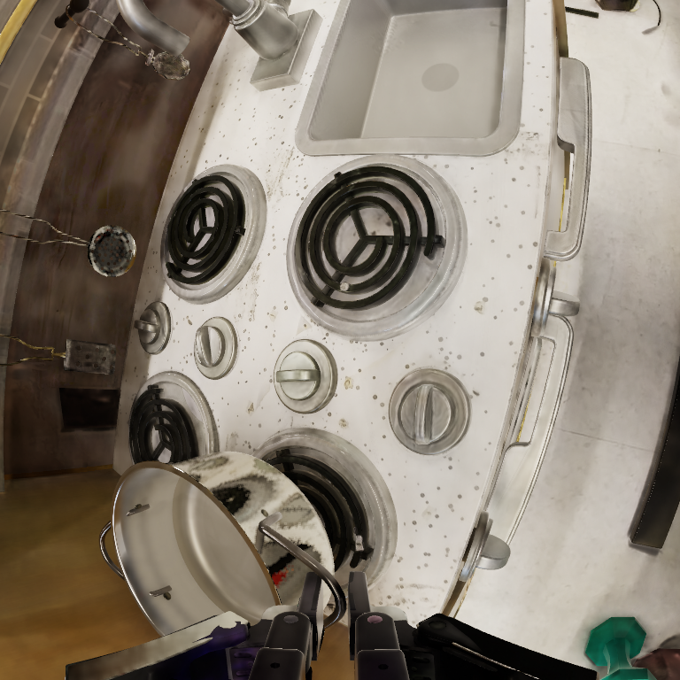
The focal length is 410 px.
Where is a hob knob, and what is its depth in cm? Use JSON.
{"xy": [421, 404], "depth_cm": 23.0}
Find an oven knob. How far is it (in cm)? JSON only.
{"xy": [494, 548], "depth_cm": 26.2}
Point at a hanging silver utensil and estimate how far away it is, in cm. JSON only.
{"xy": [91, 257], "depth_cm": 29.9}
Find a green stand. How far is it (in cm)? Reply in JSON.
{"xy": [606, 648], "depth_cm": 53.7}
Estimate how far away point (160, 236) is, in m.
0.397
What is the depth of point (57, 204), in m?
0.302
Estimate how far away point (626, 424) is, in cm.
63.0
